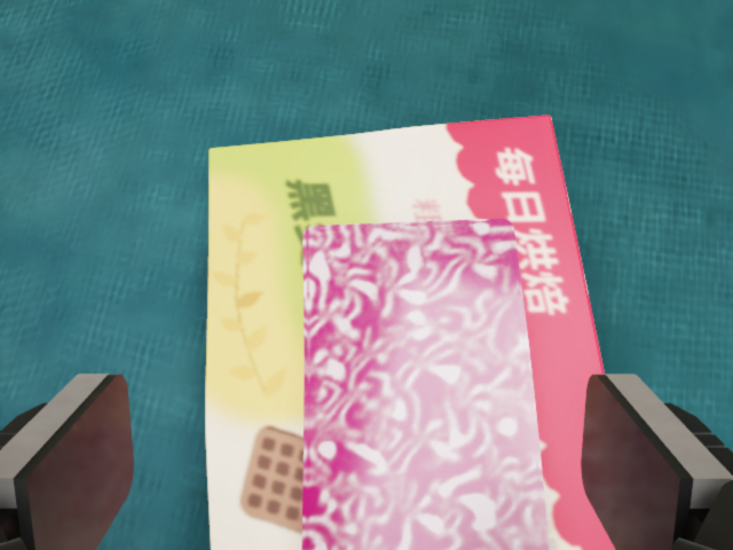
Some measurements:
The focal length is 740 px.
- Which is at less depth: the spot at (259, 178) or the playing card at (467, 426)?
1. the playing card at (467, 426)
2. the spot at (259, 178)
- 1.
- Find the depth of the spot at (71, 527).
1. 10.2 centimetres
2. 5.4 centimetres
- 1.
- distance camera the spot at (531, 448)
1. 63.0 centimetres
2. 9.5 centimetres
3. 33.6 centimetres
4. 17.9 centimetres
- 4.
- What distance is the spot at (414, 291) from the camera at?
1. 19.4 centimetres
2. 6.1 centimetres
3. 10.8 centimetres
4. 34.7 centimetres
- 1.
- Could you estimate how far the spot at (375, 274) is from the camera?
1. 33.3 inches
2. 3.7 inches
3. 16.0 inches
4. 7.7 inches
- 4.
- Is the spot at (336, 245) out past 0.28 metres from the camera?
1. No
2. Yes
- 1.
